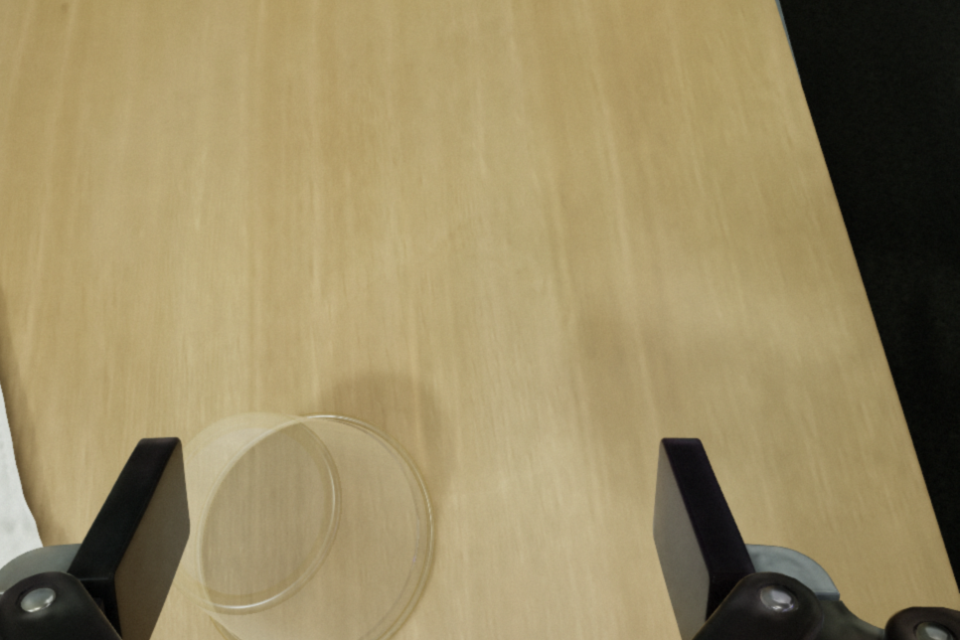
Prompt: In gripper-forward terms, how far away is the spot at pixel (x=297, y=262) from the tips, in meters? A rough figure will do. Reply in plain English.
Response: About 0.21 meters, forward only.

Prompt: What is the depth gap between the gripper fingertips and the spot at pixel (x=117, y=409), along the approach direction only, in meters? A rough figure will do. Reply in plain English.
Response: The spot at pixel (x=117, y=409): 0.18 meters.

Prompt: Going 0.4 meters along the direction the fingers point: short of the spot at pixel (x=69, y=380) still? Reply YES or NO.
Response: NO

Prompt: Can you confirm the jaws are lined up with the spot at pixel (x=297, y=262) to within 0.05 meters? Reply YES or NO.
Response: NO

Prompt: distance left right from fingers to the spot at pixel (x=117, y=409), in meters? A rough figure will do. Reply in plain English.
Response: Looks like 0.13 meters left.

